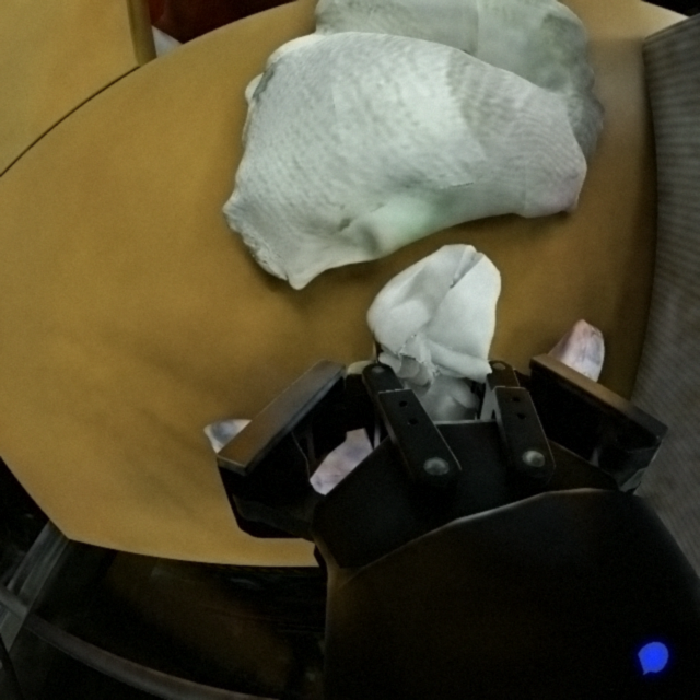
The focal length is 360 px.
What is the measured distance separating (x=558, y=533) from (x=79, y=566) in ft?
2.74

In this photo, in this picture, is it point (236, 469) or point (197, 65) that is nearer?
point (236, 469)

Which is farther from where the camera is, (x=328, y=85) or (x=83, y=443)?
(x=83, y=443)

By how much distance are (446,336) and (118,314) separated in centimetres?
21.6

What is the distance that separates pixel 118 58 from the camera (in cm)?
13.3

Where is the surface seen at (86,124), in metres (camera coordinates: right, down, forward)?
(-0.169, -0.145, 0.152)

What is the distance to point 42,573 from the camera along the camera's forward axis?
1.261 ft

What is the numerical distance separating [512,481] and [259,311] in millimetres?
170

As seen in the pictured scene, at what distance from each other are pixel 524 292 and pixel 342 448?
0.15 metres

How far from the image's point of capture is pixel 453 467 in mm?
77

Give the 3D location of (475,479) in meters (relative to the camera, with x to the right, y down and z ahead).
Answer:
(0.031, 0.032, 0.080)

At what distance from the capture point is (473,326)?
0.418 ft

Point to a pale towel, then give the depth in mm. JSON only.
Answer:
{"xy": [432, 155], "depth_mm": 110}

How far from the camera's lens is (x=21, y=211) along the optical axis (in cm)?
17.7

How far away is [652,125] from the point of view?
133mm

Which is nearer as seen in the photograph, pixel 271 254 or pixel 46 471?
pixel 271 254

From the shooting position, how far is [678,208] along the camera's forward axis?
136 millimetres

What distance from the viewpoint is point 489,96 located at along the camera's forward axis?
102mm
